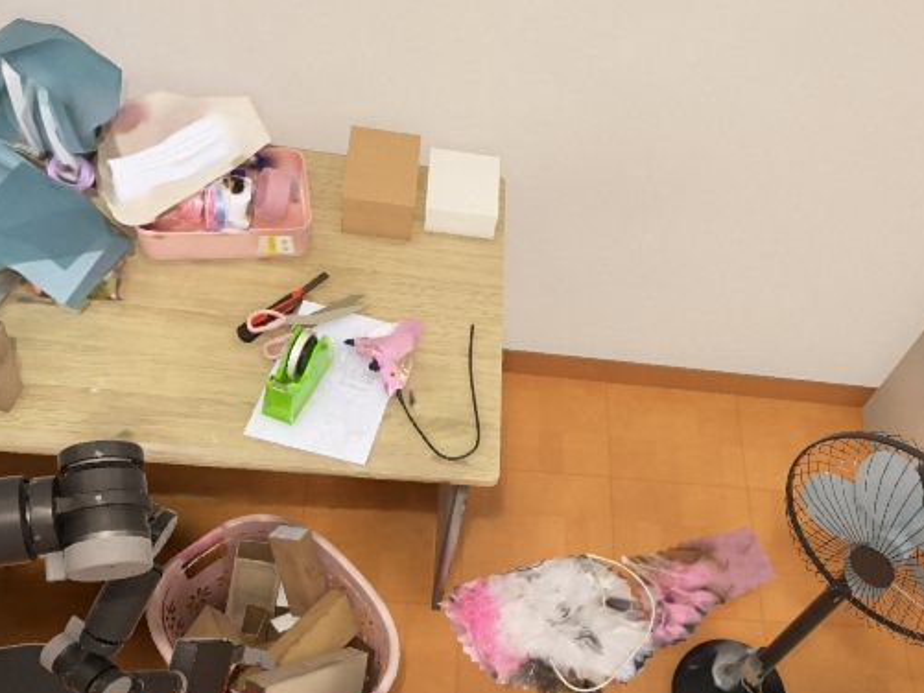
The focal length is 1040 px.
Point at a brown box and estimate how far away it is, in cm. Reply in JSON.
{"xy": [382, 214], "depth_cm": 209.6}
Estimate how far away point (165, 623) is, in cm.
199.3
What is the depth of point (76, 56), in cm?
189.5
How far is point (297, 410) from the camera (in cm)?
187.6
